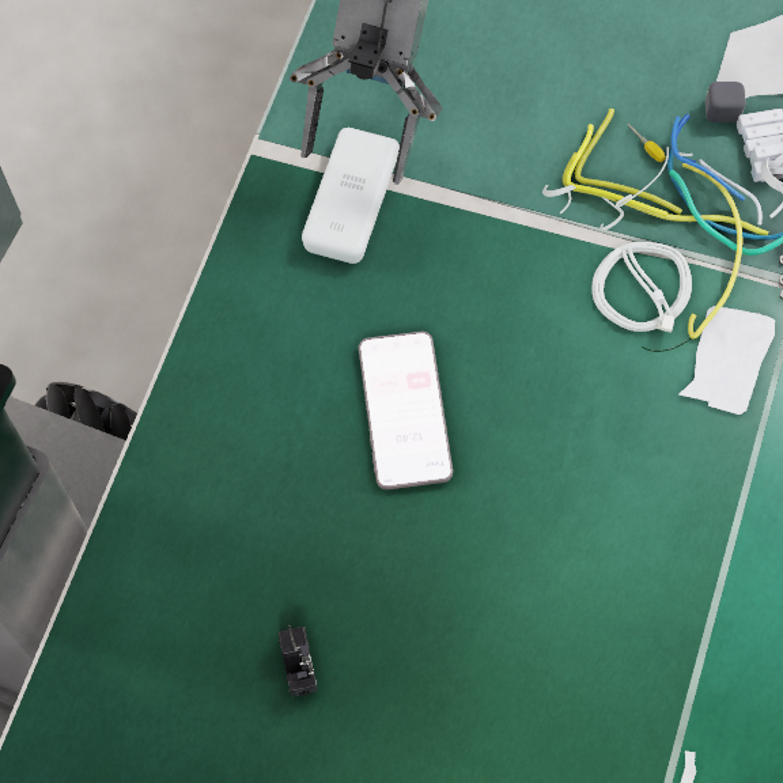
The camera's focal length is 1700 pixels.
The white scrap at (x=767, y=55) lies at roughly 6 ft from the camera.
